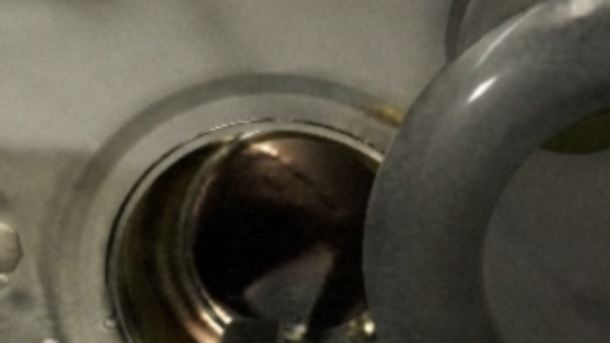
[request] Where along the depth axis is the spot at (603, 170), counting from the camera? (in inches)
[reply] About 11 inches from the camera.
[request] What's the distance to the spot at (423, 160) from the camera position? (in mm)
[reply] Roughly 176 millimetres from the viewpoint.
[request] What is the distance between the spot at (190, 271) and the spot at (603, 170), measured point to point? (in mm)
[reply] I'd say 136 millimetres.
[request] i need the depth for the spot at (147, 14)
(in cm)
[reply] Looks like 31 centimetres.
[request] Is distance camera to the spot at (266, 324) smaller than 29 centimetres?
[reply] yes
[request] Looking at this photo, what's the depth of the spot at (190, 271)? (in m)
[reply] Depth: 0.37 metres.
